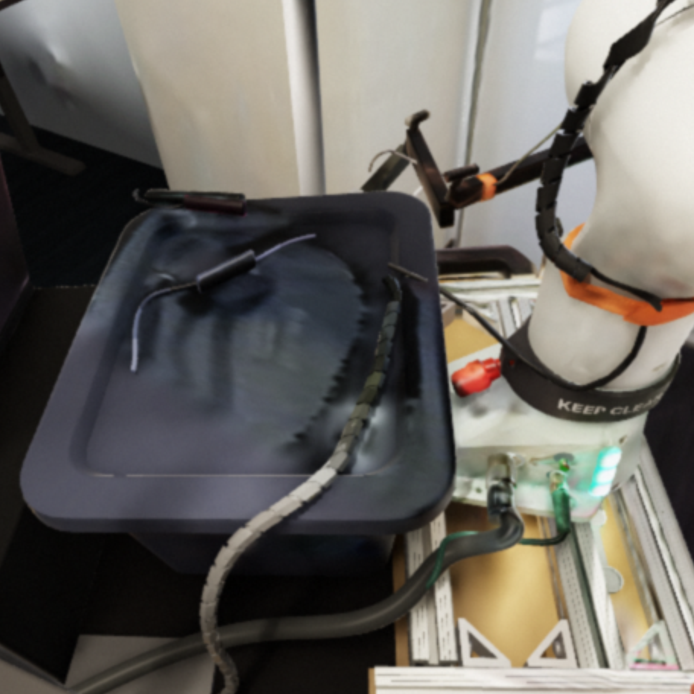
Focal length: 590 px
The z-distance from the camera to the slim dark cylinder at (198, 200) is 61.8cm.
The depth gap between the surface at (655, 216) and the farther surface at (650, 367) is 15.0cm.
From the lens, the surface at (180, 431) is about 45.0cm away.
